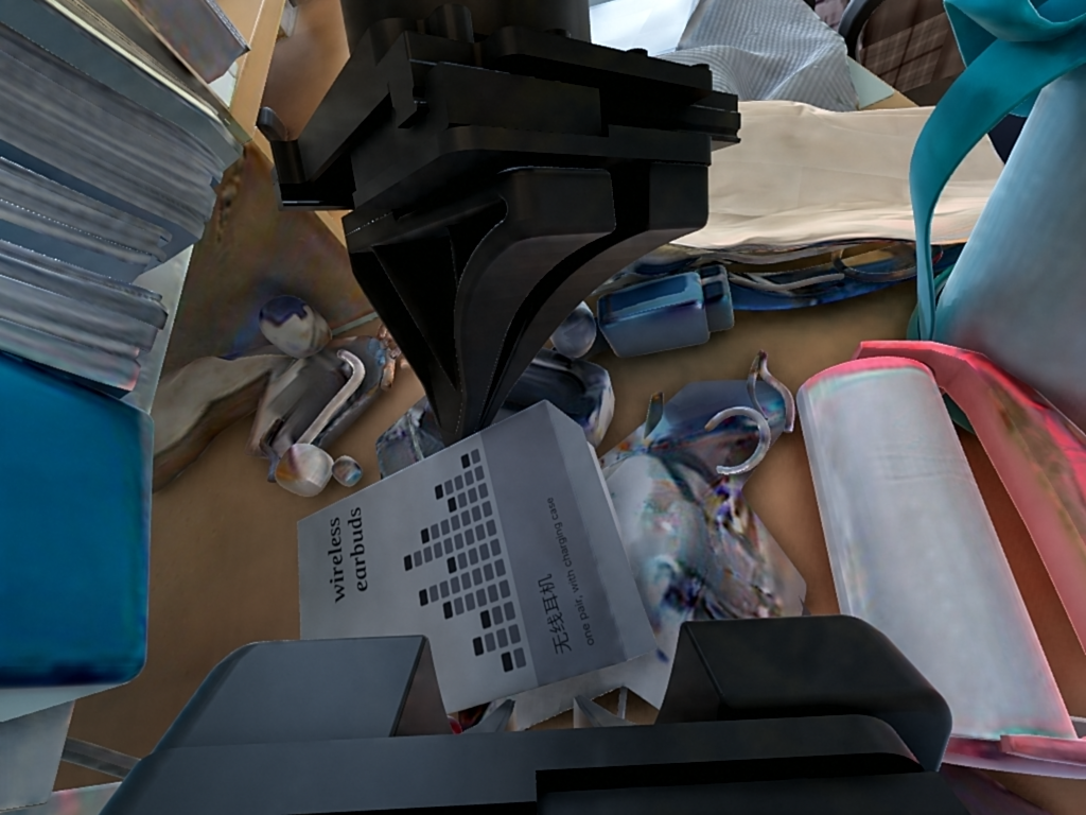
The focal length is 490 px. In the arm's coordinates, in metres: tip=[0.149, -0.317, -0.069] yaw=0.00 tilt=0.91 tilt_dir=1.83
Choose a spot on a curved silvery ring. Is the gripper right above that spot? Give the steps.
Curved silvery ring: at (762, 448)
Going straight down, the gripper lands at: (560, 709)
Gap right in the picture ≈ 0.080 m
Gap up in the picture ≈ 0.076 m
Picture right, in the arm's axes = (cos(yaw), sin(yaw)) = (cos(0.00), sin(0.00)) = (1.000, 0.000)
Picture up, in the arm's axes = (-sin(yaw), cos(yaw)) = (0.000, 1.000)
Move = gap right × picture right + gap up × picture up = 0.080 × (1.000, 0.000) + 0.076 × (0.000, 1.000) = (0.080, 0.076) m
New position = tip + move = (0.149, -0.317) + (0.080, 0.076) = (0.229, -0.241) m
Distance to move = √(0.080² + 0.076²) = 0.110 m
Lined up (within 0.02 m)? 0.110 ≥ 0.02, so no
